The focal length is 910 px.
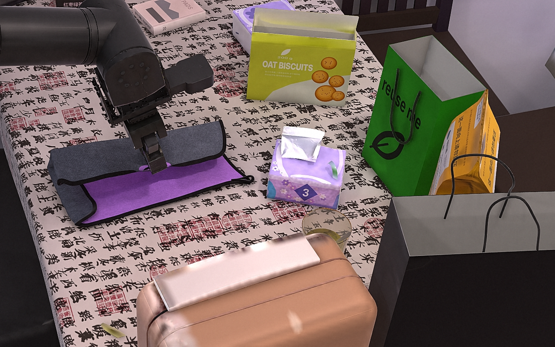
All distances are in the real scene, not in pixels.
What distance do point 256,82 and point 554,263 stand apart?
0.771 m

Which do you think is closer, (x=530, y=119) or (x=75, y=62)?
(x=75, y=62)

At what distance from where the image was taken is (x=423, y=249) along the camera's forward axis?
126.5 cm

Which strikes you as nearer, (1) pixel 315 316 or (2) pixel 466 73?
(1) pixel 315 316

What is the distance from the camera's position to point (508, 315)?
1.227m

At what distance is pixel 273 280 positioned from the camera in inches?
45.93

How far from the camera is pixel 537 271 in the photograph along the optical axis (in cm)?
116.7

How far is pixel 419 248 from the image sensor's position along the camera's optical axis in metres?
1.263

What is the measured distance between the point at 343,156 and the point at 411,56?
211mm

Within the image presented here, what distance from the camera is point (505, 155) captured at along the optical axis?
218.1 centimetres

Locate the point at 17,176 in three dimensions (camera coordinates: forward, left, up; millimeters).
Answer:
(1655, 475, -5)

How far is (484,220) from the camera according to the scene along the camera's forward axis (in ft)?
4.066

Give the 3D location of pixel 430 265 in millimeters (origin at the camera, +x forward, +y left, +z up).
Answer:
(1127, -191, -114)

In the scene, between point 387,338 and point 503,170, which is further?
point 503,170

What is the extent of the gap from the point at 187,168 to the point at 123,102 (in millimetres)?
397

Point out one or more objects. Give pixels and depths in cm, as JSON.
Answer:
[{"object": "white flat box", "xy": [197, 276], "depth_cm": 114.5}, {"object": "purple tissue pack", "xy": [308, 167], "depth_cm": 157.7}, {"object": "yellow green snack box", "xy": [291, 47], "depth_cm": 169.2}]

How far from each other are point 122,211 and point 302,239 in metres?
0.438

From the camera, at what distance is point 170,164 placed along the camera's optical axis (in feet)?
5.099
